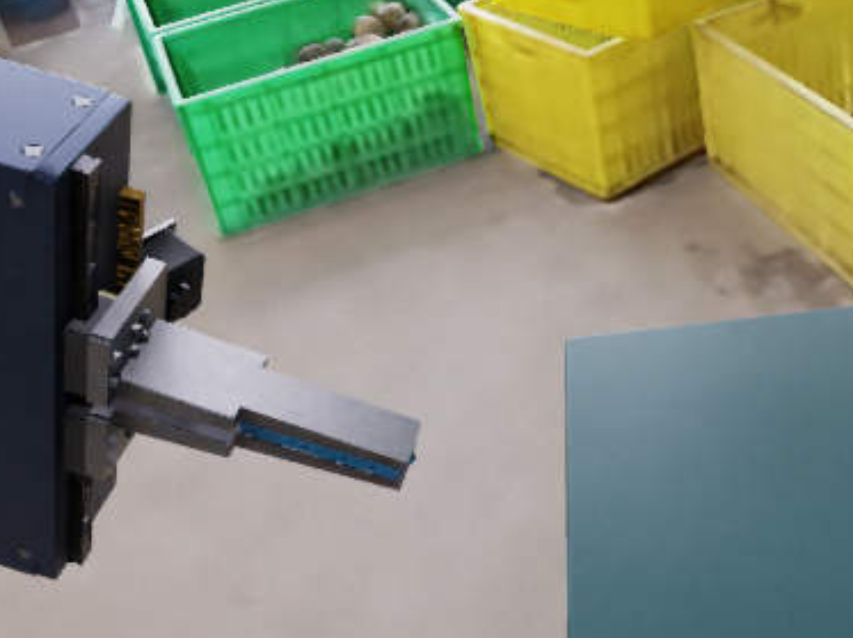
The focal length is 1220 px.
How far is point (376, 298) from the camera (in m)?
1.799
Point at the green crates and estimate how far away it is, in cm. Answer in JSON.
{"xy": [236, 110], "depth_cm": 194.6}
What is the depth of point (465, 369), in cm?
161.4
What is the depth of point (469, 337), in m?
1.674
